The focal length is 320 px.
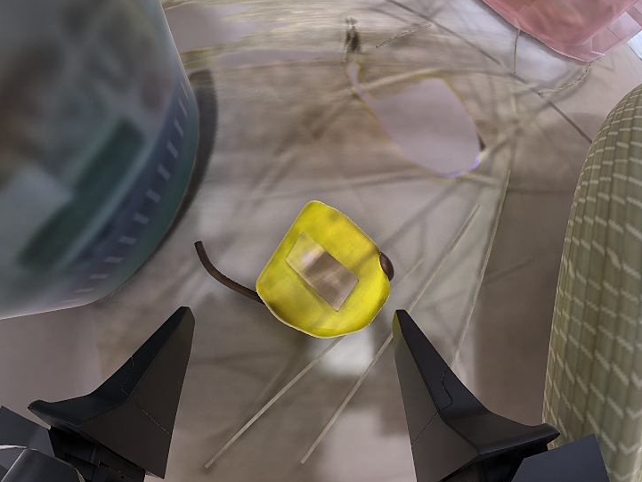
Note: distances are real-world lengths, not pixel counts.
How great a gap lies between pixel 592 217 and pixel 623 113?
63mm

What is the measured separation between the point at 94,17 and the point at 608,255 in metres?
0.190

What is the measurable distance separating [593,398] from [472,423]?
2.16 inches

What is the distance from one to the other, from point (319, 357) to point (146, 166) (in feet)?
0.434

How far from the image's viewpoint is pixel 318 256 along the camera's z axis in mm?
147

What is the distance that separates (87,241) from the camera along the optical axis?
0.111 metres

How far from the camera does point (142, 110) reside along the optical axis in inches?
4.38

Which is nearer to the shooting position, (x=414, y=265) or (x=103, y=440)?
(x=103, y=440)

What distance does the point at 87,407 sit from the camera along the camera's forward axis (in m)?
0.069

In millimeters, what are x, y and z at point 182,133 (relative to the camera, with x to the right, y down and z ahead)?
(-78, -61, 161)

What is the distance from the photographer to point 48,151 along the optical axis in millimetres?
68

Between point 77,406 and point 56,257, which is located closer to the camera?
point 77,406

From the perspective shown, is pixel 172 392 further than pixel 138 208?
No

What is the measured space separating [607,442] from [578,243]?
81 millimetres

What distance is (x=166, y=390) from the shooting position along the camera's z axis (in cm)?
10.5

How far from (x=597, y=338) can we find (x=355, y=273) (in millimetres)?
112

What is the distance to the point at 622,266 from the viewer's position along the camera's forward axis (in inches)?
2.96

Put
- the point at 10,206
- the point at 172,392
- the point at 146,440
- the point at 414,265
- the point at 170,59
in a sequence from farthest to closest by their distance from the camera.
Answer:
the point at 414,265
the point at 170,59
the point at 172,392
the point at 146,440
the point at 10,206

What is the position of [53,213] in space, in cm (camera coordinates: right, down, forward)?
(-9.2, -1.0, 8.3)

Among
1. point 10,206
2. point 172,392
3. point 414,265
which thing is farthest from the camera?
point 414,265

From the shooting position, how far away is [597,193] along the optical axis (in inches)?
3.87

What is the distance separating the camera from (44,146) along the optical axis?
0.217 ft

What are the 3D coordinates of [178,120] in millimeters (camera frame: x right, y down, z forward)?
(-77, -65, 151)
